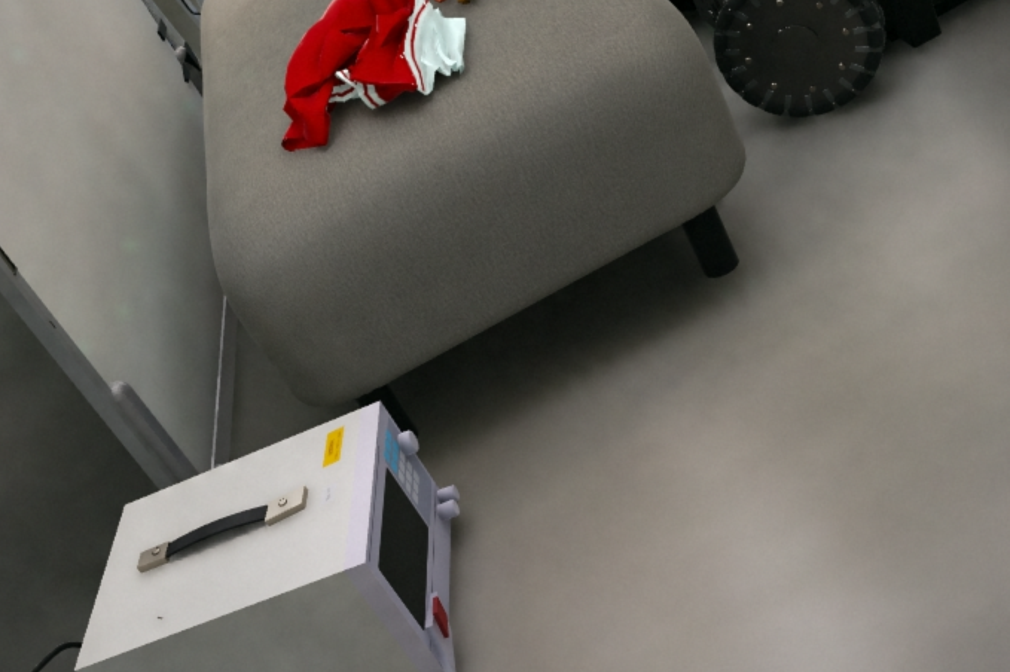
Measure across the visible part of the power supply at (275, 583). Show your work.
True size: about 38.5 cm
Edges: (81, 644), (450, 530)
Size in the image = sqrt((450 - 81)^2 + (644 - 530)^2) = 386 px
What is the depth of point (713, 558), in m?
1.312
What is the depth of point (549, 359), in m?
1.693
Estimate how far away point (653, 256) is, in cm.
175.4
